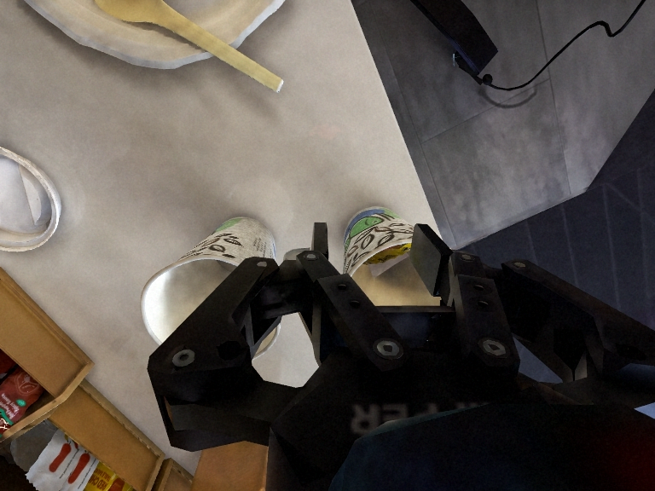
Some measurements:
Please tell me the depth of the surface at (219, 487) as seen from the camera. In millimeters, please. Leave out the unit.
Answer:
346
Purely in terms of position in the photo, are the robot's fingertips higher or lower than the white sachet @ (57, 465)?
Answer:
higher
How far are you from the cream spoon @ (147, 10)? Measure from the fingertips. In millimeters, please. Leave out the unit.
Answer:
223
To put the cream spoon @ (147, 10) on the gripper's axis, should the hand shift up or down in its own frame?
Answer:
up
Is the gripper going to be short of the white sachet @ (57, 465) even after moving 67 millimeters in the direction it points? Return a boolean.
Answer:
false
